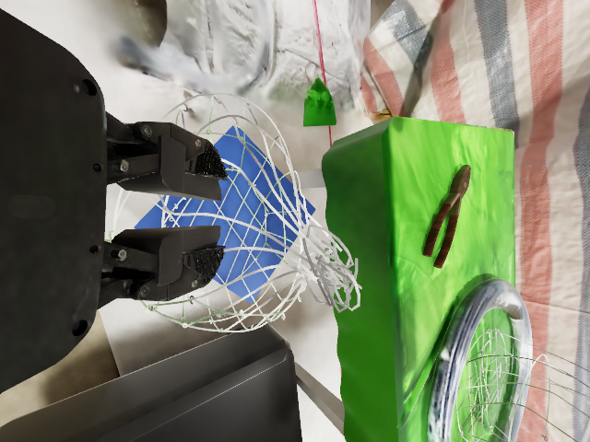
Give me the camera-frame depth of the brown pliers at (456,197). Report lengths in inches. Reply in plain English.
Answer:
Around 14.9 inches.
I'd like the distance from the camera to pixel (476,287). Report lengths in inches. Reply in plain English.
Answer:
Looks like 17.1 inches.
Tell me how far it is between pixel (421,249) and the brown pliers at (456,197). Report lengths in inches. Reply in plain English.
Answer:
Looks like 4.4 inches.
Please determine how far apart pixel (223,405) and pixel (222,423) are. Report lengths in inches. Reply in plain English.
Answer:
That's roughly 1.5 inches.
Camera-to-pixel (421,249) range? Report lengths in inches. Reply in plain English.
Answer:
Estimated at 14.0 inches.
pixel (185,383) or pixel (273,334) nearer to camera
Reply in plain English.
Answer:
Pixel (185,383), I think.
